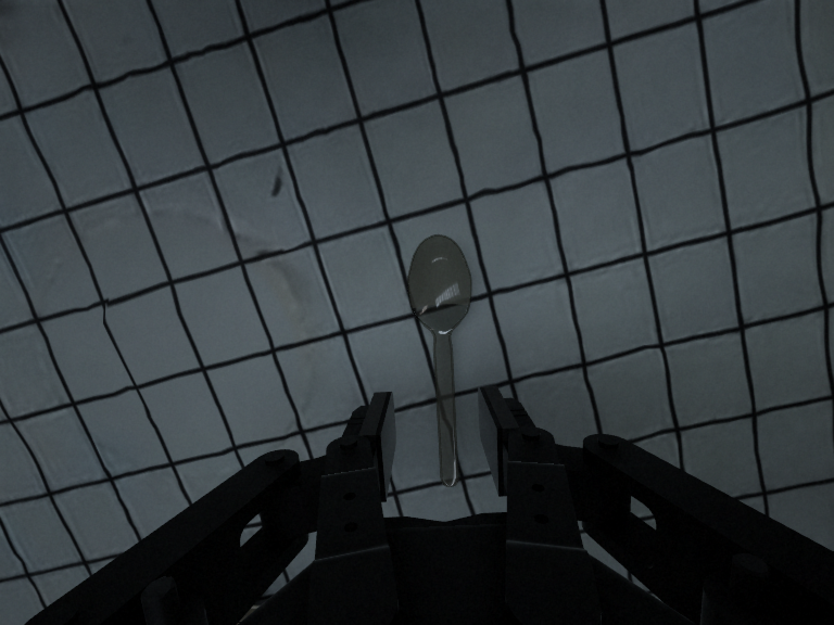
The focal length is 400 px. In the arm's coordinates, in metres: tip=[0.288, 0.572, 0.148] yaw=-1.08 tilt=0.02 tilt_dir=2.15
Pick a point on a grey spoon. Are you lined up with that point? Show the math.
Grey spoon: at (441, 289)
Going straight down, the gripper lands at: (435, 374)
Gap right in the picture ≈ 0.005 m
Gap up in the picture ≈ 0.041 m
Picture right, in the arm's axes = (cos(yaw), sin(yaw)) = (cos(-1.08), sin(-1.08)) = (0.471, -0.882)
Picture up, in the arm's axes = (-sin(yaw), cos(yaw)) = (0.882, 0.471)
Move = gap right × picture right + gap up × picture up = 0.005 × (0.471, -0.882) + 0.041 × (0.882, 0.471) = (0.039, 0.015) m
Target = tip + move = (0.288, 0.572) + (0.039, 0.015) = (0.327, 0.587) m
Distance to move = √(0.039² + 0.015²) = 0.042 m
Lined up (within 0.02 m)? 0.042 ≥ 0.02, so no
